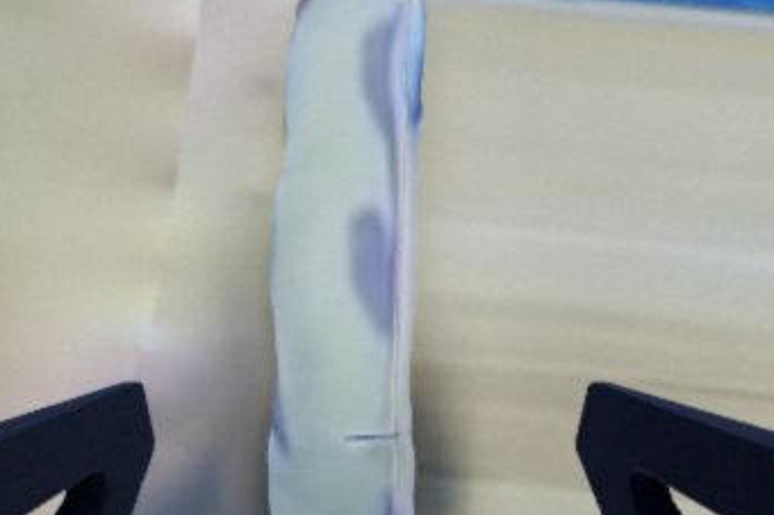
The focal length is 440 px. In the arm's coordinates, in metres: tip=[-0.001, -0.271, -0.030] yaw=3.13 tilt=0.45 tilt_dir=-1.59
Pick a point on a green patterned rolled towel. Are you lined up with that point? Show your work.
Green patterned rolled towel: at (328, 235)
Spot straight below the gripper: (360, 378)
Offset right in the picture ≈ -0.008 m
Offset up in the picture ≈ 0.040 m
Picture right, in the arm's axes = (cos(yaw), sin(yaw)) = (cos(3.13), sin(3.13)) = (-1.000, 0.012)
Picture up, in the arm's axes = (-sin(yaw), cos(yaw)) = (-0.012, -1.000)
Move = offset right · picture right + offset up · picture up = -0.008 · (-1.000, 0.012) + 0.040 · (-0.012, -1.000) = (0.008, -0.040) m
Goal = tip + move = (-0.001, -0.271) + (0.008, -0.040) = (0.007, -0.311) m
Distance to move = √(0.008² + (-0.040)²) = 0.041 m
Lined up (within 0.02 m)? 0.041 ≥ 0.02, so no
